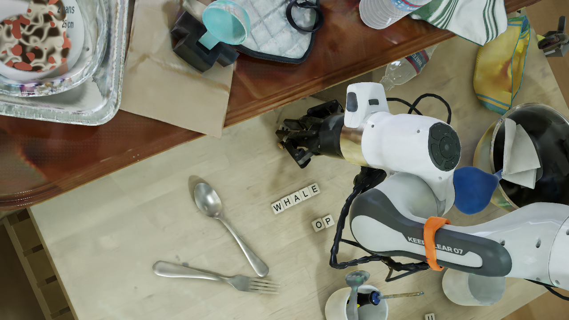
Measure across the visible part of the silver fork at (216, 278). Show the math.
Real span ≈ 21.6 cm
Opposite edges: (152, 266), (278, 290)
Span in the image = √((278 − 152)² + (290 − 266)²) = 128 px
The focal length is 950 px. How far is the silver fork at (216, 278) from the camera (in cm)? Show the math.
Depth = focal length × real span ÷ span in the image = 950 × 21.6 ÷ 128 = 160.3 cm
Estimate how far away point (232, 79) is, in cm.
147.8
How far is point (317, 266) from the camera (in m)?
1.657
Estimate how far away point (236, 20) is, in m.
1.380
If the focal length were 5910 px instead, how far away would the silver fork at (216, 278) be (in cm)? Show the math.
Depth = focal length × real span ÷ span in the image = 5910 × 21.6 ÷ 128 = 997.3 cm
